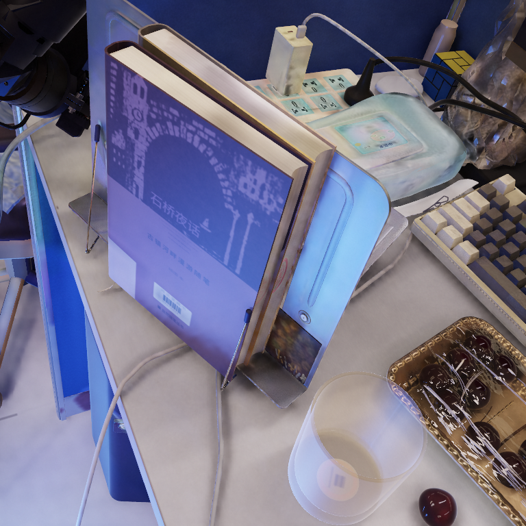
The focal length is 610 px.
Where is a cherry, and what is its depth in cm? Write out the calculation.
Position in the image: (437, 500)
Endpoints: (418, 506), (457, 506)
Apparent span = 457 − 418 = 39 px
Actual span ≈ 2.8 cm
Depth = focal length × actual span ÷ apparent span = 610 × 2.8 ÷ 39 = 43.8 cm
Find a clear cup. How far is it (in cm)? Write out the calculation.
Position in the image: (379, 424)
Endpoints: (297, 501), (403, 390)
Apparent span = √((403 − 297)² + (501 − 390)²) = 153 px
Actual span ≈ 11.1 cm
Depth = focal length × actual span ÷ apparent span = 610 × 11.1 ÷ 153 = 44.3 cm
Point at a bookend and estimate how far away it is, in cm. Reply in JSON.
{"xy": [311, 308], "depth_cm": 43.0}
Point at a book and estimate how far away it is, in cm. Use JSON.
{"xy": [193, 211], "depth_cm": 39.0}
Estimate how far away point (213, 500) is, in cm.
43.2
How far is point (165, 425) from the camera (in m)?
0.47
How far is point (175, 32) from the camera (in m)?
0.39
